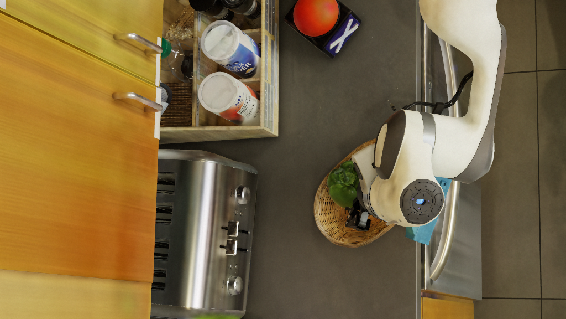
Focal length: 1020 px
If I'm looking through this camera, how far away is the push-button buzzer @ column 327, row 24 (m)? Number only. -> 1.92
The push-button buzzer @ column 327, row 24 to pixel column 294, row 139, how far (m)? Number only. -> 0.24
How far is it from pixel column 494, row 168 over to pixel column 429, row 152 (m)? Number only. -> 1.24
